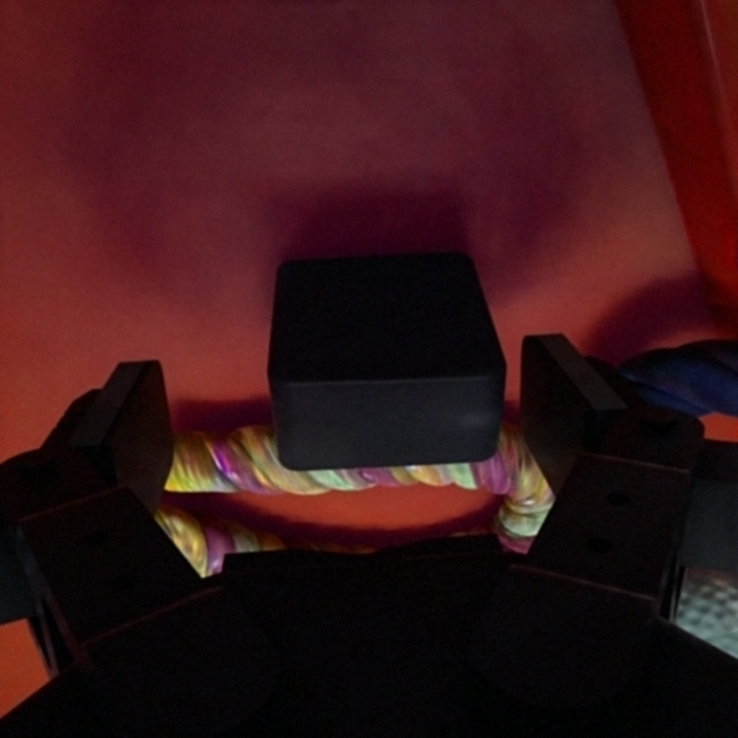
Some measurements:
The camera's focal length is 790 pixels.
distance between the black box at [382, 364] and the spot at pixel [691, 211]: 7.7 cm
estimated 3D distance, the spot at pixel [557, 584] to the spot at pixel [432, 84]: 10.9 cm
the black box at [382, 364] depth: 13.8 cm
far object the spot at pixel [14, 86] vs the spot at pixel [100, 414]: The spot at pixel [14, 86]
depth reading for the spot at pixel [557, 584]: 6.6 cm
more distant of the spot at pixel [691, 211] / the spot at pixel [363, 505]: The spot at pixel [363, 505]
